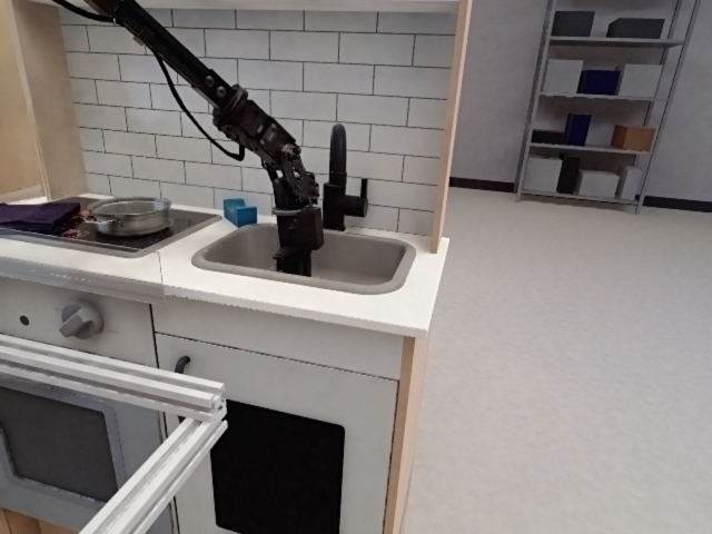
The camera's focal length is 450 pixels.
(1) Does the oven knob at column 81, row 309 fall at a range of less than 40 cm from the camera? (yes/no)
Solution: no
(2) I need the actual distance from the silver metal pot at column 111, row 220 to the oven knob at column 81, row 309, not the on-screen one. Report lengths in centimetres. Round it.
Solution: The distance is about 11 cm.
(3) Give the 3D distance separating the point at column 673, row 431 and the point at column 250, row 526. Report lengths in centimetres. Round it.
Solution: Roughly 130 cm in a straight line.
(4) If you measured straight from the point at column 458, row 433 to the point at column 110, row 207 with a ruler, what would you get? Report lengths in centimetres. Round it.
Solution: About 104 cm, straight-line.
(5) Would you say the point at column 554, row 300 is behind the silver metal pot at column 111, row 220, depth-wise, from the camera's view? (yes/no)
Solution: yes
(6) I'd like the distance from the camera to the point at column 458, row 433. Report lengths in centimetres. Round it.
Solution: Maybe 125 cm.
